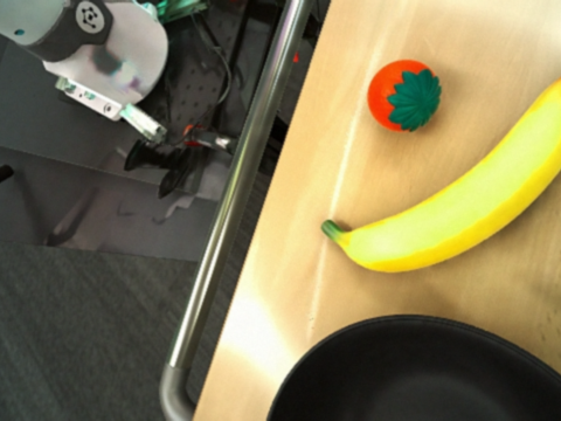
Need to know the nearer one: the yellow banana at (527, 165) or the red toy strawberry at (410, 102).
(A) the yellow banana
(B) the red toy strawberry

A

I'd like the distance from the camera to the surface at (338, 247).
(A) 19.2 in
(B) 10.6 in

B

What distance is there between the surface at (332, 8) and the red toy strawberry at (410, 102)?
(A) 14.6 in
(B) 5.4 in
(C) 8.9 in
(D) 24.0 in

B

Which is closest to the camera between the surface at (389, 303) and the surface at (332, 8)?
(A) the surface at (332, 8)
(B) the surface at (389, 303)

B

Work out how far the surface at (475, 81) is from the camera's viewpoint.
(A) 17.3 in
(B) 9.7 in

B

Guess how far the surface at (62, 2) is from the lens.
(A) 3.2 in
(B) 9.8 in
(C) 17.2 in
(D) 5.6 in

C

If you measured straight from the yellow banana at (527, 165) to the surface at (475, 81) with a ruler, what would you get?
(A) 3.3 in
(B) 1.6 in

A

